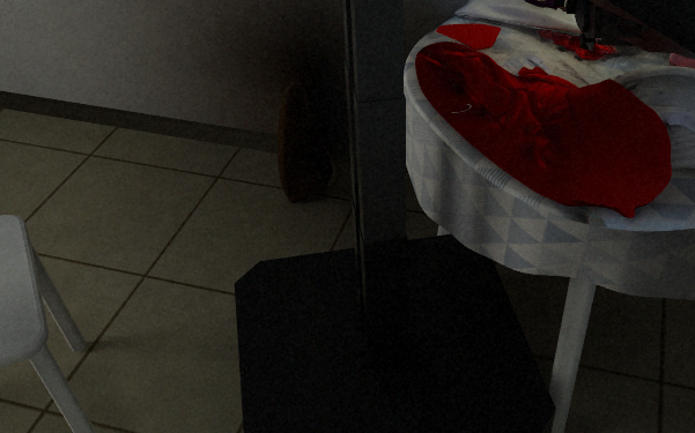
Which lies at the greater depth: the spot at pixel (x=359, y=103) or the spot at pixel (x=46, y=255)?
The spot at pixel (x=46, y=255).

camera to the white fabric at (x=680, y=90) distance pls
Approx. 1.31 m.

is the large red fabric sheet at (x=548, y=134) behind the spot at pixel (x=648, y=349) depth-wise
Nope.

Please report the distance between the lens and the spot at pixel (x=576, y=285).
Approx. 1.45 m.

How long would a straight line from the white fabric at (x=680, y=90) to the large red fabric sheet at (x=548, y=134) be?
Approx. 0.24 m.

